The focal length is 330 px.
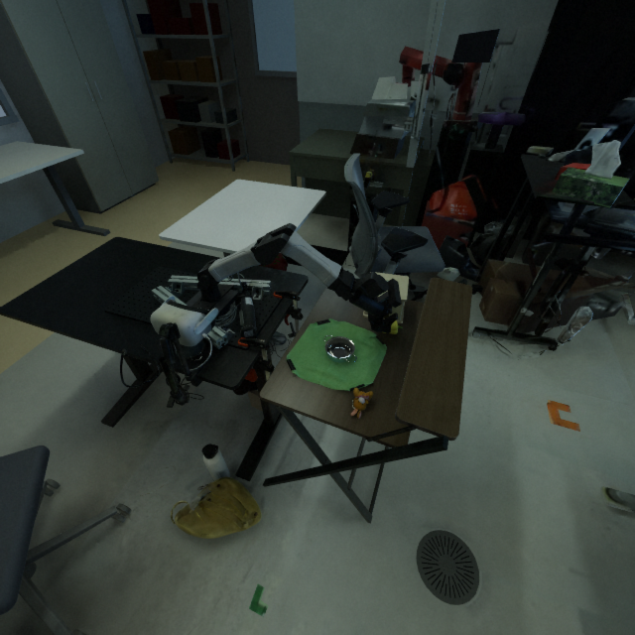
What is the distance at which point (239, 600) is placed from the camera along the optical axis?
117.7 centimetres

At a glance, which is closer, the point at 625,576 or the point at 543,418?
the point at 625,576

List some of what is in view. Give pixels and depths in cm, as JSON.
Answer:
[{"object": "headset", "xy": [201, 323], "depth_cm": 96.1}, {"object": "silver pot", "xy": [341, 348], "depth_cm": 112.3}, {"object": "green cloth", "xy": [317, 367], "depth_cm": 106.3}]

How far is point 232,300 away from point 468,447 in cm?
131.4

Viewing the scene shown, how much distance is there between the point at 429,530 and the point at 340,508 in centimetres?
36.5

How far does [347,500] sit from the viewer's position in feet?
4.65

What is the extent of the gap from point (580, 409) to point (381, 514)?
1.24m

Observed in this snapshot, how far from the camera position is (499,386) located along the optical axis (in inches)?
72.68

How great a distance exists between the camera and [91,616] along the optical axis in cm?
114.8

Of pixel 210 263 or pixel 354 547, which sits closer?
pixel 210 263

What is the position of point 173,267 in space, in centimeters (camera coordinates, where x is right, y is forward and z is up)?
(-63.3, 143.3, 22.0)

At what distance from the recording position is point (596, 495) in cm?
142.9

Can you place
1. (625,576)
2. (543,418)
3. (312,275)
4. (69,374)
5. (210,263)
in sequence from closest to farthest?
(210,263), (625,576), (543,418), (69,374), (312,275)

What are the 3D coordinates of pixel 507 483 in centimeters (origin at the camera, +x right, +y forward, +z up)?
(85.2, 146.6, -74.5)

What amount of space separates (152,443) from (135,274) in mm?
831

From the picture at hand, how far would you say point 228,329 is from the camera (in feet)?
3.67

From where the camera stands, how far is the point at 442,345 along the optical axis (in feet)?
3.16

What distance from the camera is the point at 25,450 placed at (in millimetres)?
1093
